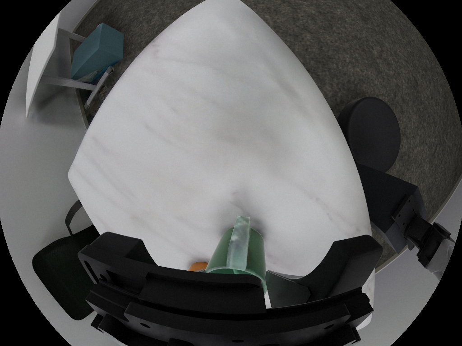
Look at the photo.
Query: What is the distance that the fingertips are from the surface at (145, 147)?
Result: 10.2 inches
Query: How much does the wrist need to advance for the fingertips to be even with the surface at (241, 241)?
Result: 1.7 inches
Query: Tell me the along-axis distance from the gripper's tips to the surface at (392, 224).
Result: 3.7 inches
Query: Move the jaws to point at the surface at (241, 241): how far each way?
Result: 0.2 inches right; 0.3 inches up
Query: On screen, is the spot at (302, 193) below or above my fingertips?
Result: above
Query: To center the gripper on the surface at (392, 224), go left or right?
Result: right
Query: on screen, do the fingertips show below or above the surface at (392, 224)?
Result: below
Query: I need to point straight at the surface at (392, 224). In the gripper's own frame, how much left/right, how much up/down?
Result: 14.0 inches right; 1.5 inches down
